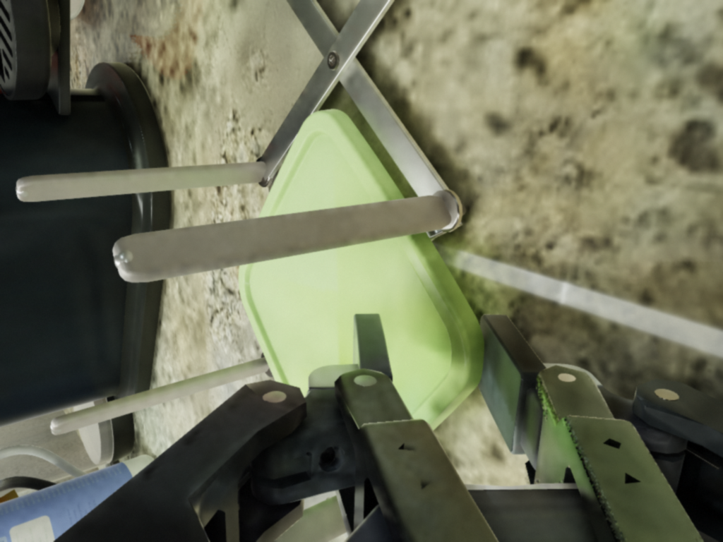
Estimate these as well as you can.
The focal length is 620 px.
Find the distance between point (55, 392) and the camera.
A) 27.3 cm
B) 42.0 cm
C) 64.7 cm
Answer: B
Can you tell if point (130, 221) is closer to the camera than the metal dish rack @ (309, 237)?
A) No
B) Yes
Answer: A
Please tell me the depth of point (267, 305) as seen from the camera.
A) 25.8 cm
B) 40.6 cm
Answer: A
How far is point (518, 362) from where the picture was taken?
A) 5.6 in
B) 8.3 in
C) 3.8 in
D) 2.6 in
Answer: A
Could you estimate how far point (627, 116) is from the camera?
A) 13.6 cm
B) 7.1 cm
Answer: A
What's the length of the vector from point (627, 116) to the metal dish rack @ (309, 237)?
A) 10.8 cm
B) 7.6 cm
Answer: B
